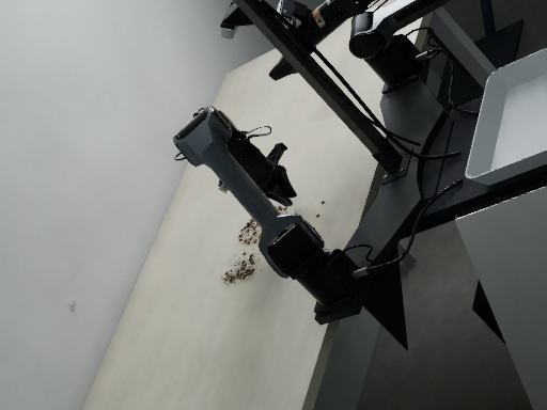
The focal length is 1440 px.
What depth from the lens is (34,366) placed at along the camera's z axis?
3.004m

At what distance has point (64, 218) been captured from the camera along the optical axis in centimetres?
319.3

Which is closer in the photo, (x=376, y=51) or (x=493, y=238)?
(x=493, y=238)

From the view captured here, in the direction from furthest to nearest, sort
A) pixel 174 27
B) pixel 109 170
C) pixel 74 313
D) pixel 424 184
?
1. pixel 174 27
2. pixel 109 170
3. pixel 74 313
4. pixel 424 184

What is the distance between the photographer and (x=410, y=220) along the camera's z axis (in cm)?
262.6

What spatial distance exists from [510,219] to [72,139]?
1179mm

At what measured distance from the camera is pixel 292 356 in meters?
2.628

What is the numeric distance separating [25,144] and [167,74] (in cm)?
53.9

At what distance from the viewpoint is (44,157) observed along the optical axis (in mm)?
3205

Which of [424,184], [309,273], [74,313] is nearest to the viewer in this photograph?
[309,273]

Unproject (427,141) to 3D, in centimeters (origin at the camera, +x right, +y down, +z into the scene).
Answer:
(29.7, -12.2, 276.5)

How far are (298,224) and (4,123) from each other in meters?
0.913

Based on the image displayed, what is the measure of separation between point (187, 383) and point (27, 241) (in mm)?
527

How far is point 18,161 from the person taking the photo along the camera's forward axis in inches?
123.86

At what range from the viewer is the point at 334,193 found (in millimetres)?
2926

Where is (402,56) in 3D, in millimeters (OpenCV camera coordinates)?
(262, -303, 2922)

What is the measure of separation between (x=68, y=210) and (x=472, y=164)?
1.038 m

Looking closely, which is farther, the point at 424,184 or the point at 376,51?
the point at 376,51

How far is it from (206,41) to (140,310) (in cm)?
87.5

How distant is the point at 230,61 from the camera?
3.788m

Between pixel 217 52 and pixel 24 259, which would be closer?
pixel 24 259

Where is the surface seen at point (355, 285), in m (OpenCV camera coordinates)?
(0.145, 0.143, 2.554)

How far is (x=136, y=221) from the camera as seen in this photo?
335.2cm
